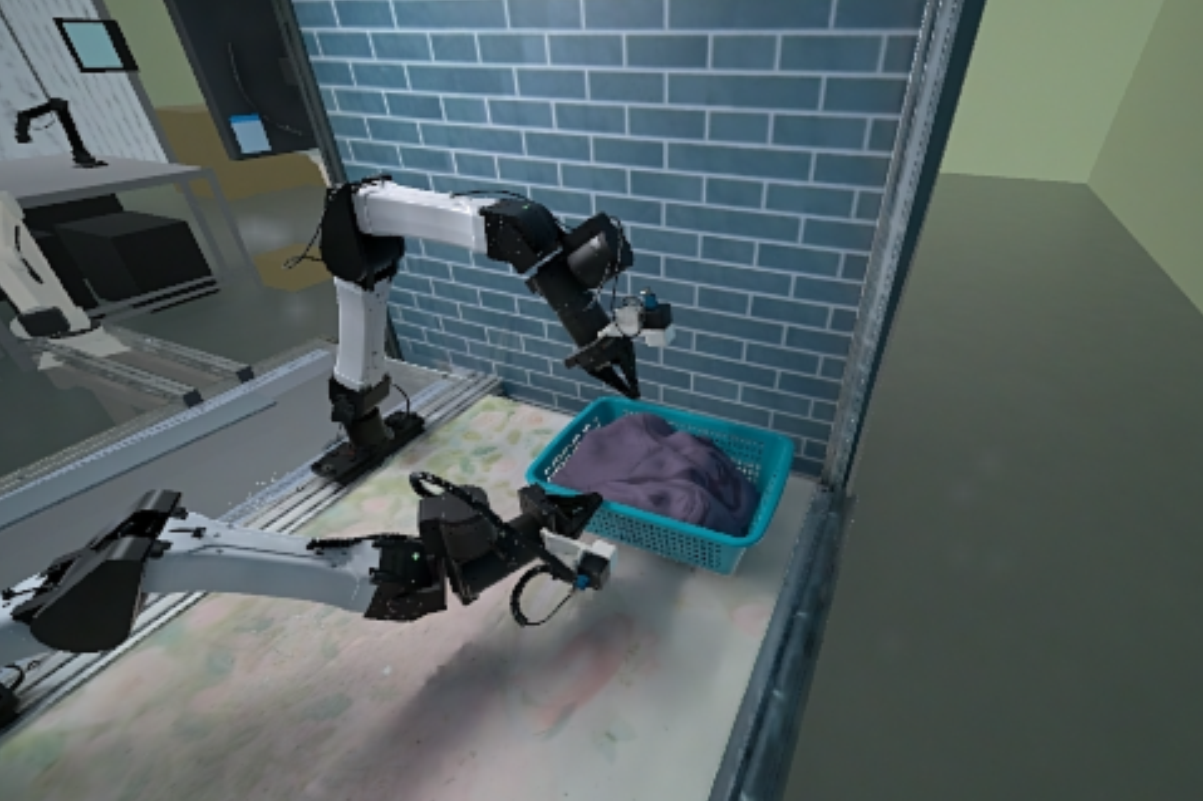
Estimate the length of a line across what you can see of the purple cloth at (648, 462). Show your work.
True span ≈ 28.5 cm
Edge pixels: (580, 442), (757, 494)
Apparent span = √((757 − 580)² + (494 − 442)²) = 184 px
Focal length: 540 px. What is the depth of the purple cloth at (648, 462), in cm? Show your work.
Depth = focal length × true span ÷ apparent span = 540 × 28.5 ÷ 184 = 83.6 cm
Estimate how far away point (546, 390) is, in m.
1.167
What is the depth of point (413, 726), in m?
0.594
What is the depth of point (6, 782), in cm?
54.7
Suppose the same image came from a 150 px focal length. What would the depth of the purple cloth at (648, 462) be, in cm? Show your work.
Depth = focal length × true span ÷ apparent span = 150 × 28.5 ÷ 184 = 23.2 cm
